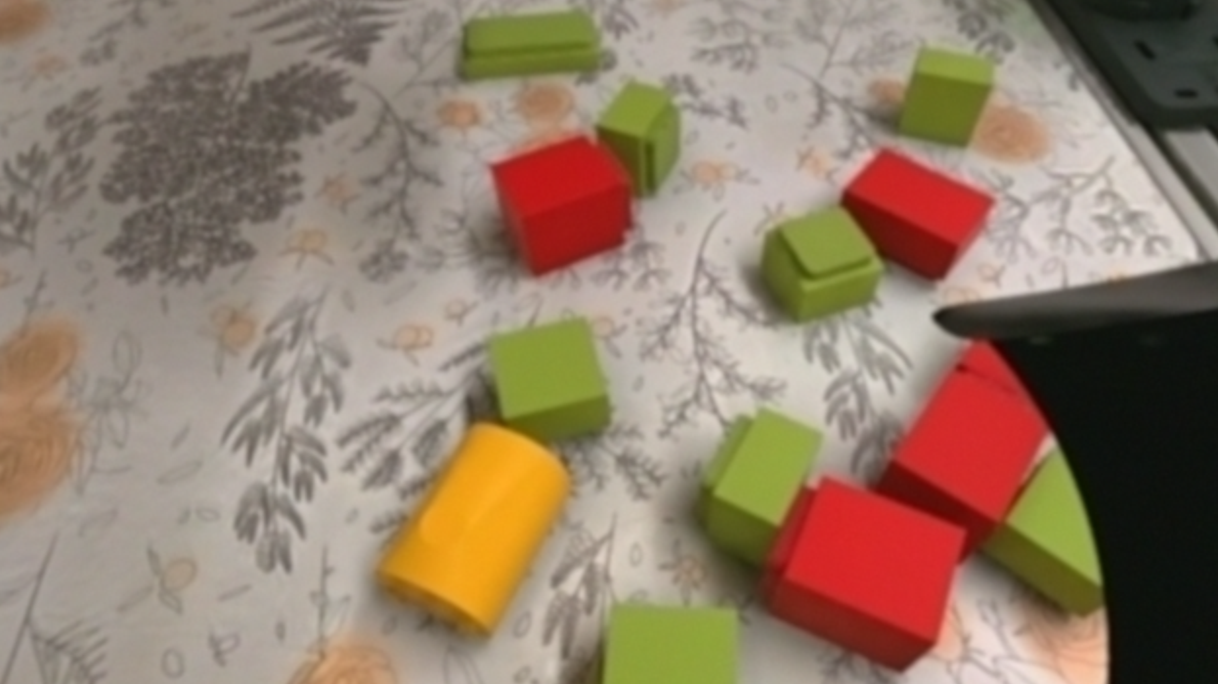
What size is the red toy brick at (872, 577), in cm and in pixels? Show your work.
True span ≈ 4.3 cm
Opposite edges: (776, 539), (946, 607)
Span in pixels = √((946 - 776)² + (607 - 539)²) = 183 px
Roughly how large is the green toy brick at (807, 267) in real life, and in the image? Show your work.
True span ≈ 3.9 cm
Opposite edges: (768, 280), (872, 248)
Span in pixels = √((872 - 768)² + (280 - 248)²) = 109 px
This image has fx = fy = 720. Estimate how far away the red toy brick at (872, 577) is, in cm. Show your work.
Distance from the camera = focal length · true span / span in pixels = 720 · 4.3 / 183 = 16.9 cm
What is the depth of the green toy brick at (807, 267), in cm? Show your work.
Distance from the camera = focal length · true span / span in pixels = 720 · 3.9 / 109 = 25.8 cm
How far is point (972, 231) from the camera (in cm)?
25.9
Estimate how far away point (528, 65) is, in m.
0.342
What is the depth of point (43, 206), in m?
0.293
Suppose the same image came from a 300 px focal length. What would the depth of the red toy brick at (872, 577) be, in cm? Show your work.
Distance from the camera = focal length · true span / span in pixels = 300 · 4.3 / 183 = 7.0 cm
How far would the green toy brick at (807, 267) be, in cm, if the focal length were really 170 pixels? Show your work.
Distance from the camera = focal length · true span / span in pixels = 170 · 3.9 / 109 = 6.1 cm
